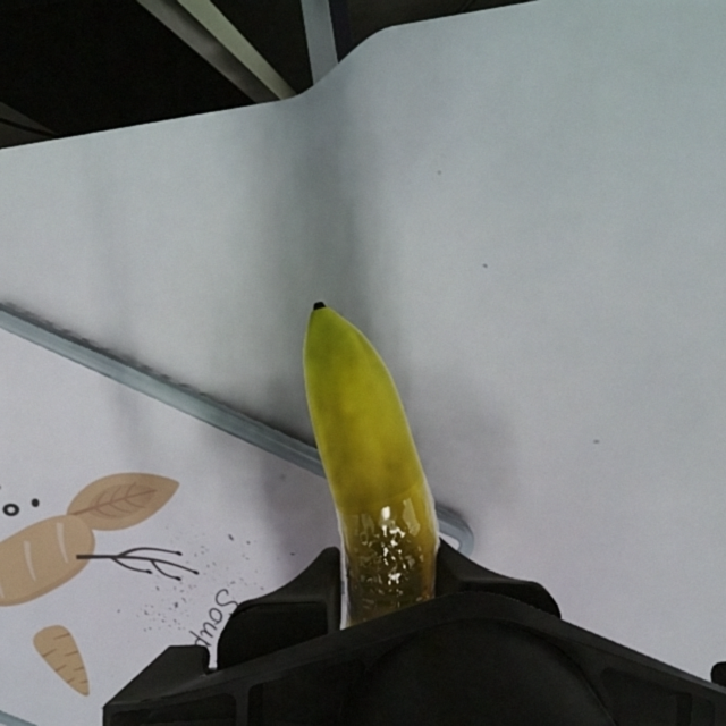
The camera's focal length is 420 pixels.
Query: Who's farther from the camera here, the spot at (705,295) or the yellow banana at pixel (398,541)?
Result: spot at (705,295)
Query: Guess how far the spot at (678,140) is from the lens. Give it in inches. Leave out the unit.
Result: 8.4
Query: Which is nearer to the camera, would you say: the spot at (300,183) or the spot at (576,677)?
Result: spot at (576,677)
Query: I'd like the distance from the camera to the spot at (180,212). Give it in inches. Leave out the unit.
Result: 8.5
Query: Estimate the camera's range to the spot at (134,247). Give it in inches. Leave out the unit.
Result: 8.6
Query: Depth estimate for the spot at (3,555), please. Give it in inches. Leave out the unit.
Result: 9.0
